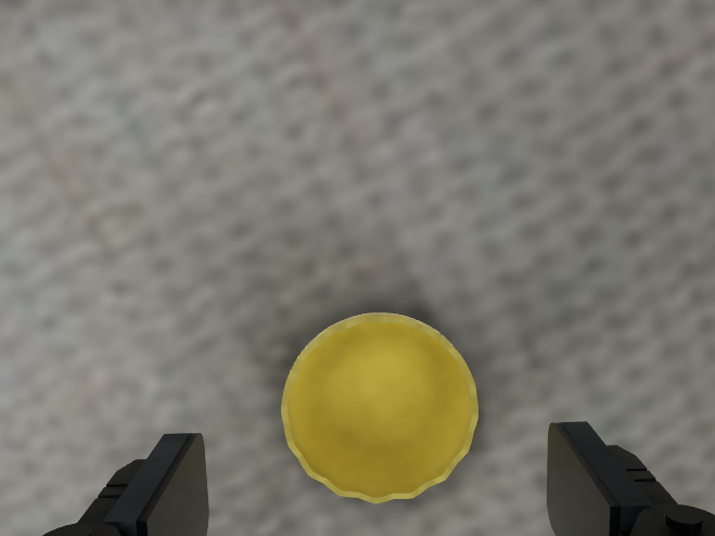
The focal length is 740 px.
Depth of point column 343, row 177 from the viewer? Reply in plain English.
Estimated at 19 centimetres.
Checking: how far is point column 425, row 99 from the yellow disc near column 378, row 372? Reply in plain English.
About 7 centimetres.
Estimate the real-world distance between point column 64, row 331 and point column 577, row 462. Reply in plain English.
About 13 centimetres apart.
which one closer to camera, the yellow disc near column 378, row 372 or point column 577, row 462? Reply in plain English.
The closer one is point column 577, row 462.
how far away is point column 181, row 222 from the camera in this shot
Reply in plain English.
Point column 181, row 222 sits about 19 centimetres away.
